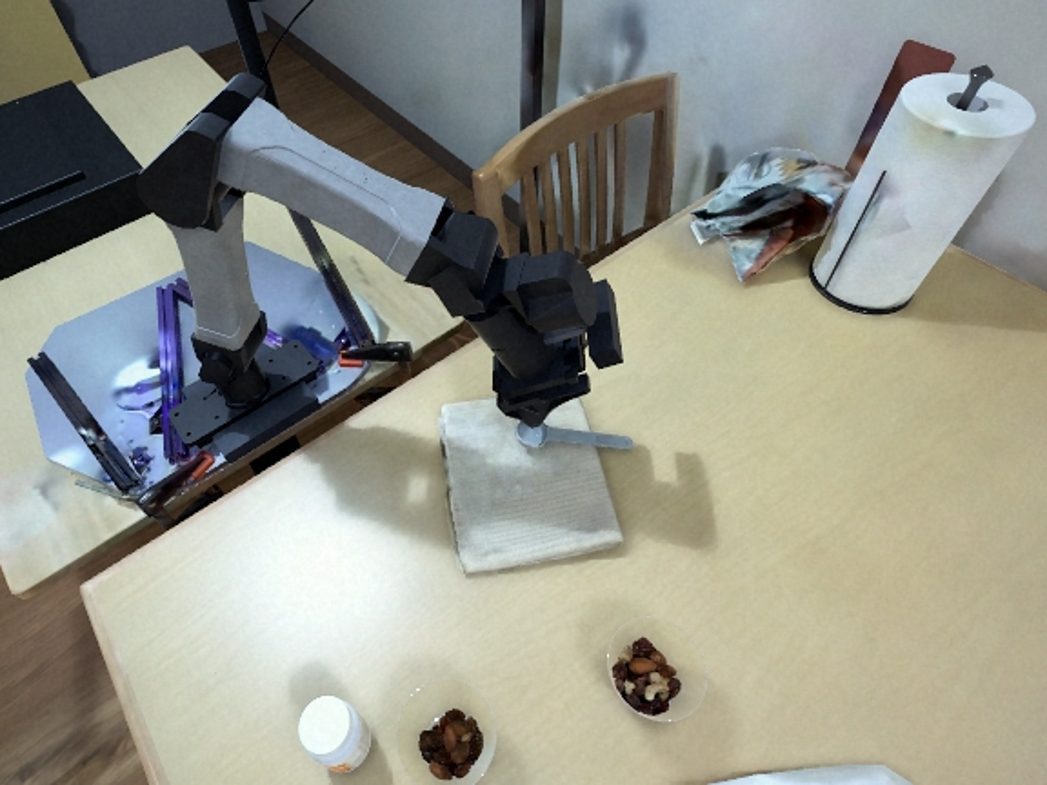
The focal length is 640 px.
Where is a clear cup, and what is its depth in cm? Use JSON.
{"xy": [658, 635], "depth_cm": 62.5}
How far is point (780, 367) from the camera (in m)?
0.869
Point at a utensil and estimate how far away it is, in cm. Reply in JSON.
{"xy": [540, 435], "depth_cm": 80.2}
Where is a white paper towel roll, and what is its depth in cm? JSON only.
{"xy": [953, 164], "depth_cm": 72.9}
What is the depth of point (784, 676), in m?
0.633
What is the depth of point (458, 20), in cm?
193.2
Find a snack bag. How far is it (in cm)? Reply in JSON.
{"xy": [762, 206], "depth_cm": 107.2}
